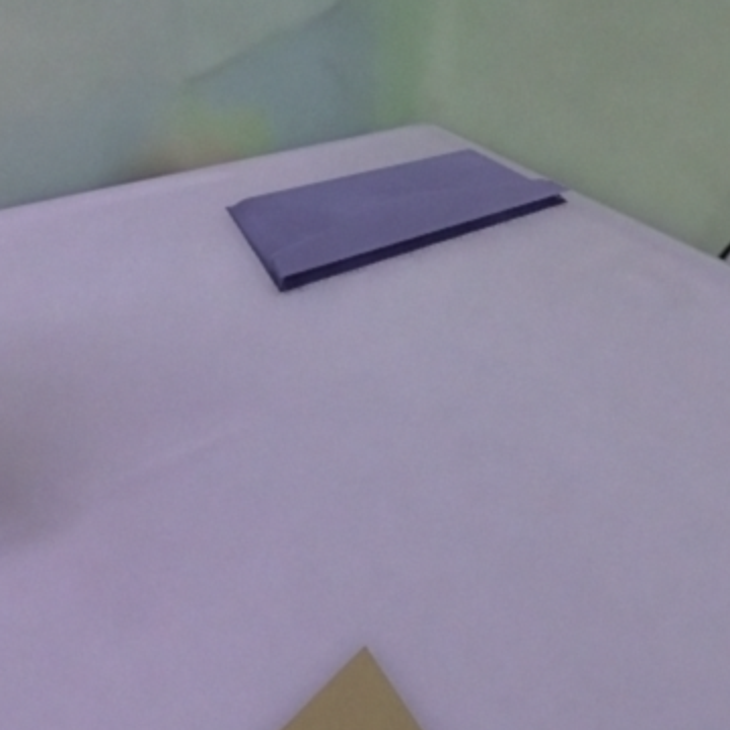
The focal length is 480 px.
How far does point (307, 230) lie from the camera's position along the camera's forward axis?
0.275 meters

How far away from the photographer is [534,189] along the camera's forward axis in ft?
1.009

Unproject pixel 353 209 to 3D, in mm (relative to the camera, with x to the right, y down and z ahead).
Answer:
(-6, -127, 290)

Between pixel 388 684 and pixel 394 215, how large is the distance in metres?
0.232

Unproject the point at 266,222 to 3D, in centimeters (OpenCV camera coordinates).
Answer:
(-6.1, -11.4, 28.1)

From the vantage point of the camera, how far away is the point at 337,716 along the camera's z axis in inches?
5.77

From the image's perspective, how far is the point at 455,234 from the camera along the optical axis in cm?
28.8

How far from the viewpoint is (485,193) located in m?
0.304

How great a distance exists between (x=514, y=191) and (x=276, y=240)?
170 millimetres

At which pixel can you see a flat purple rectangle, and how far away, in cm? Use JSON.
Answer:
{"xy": [351, 207], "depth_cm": 29.2}

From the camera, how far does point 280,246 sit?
0.264m

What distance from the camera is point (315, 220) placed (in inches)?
11.12

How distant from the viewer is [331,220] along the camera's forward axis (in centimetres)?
28.2
